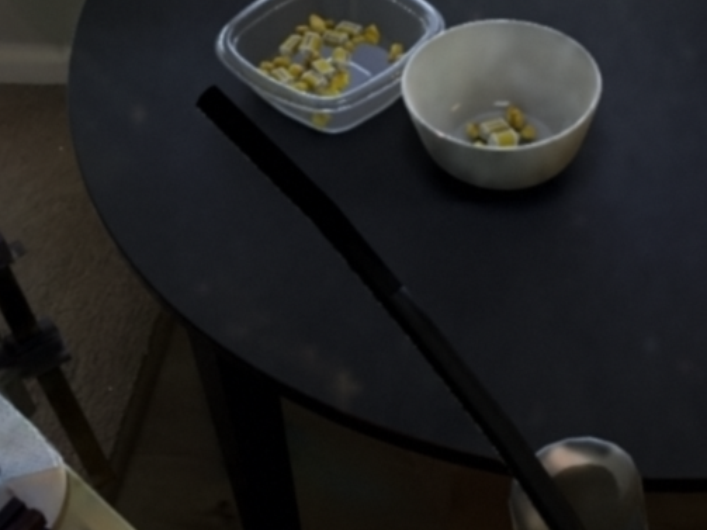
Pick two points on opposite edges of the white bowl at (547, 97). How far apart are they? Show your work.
True size: about 16.0 cm
Opposite edges: (406, 64), (584, 135)
Size in pixels = sqrt((584 - 406)^2 + (135 - 64)^2) = 192 px
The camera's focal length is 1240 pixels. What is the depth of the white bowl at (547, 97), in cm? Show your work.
Distance from the camera = focal length * true size / size in pixels = 1240 * 16.0 / 192 = 103.3 cm
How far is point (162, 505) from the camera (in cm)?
161.7
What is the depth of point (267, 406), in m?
1.147
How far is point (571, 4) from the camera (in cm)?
119.6
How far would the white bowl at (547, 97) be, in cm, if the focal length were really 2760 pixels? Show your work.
Distance from the camera = focal length * true size / size in pixels = 2760 * 16.0 / 192 = 230.0 cm
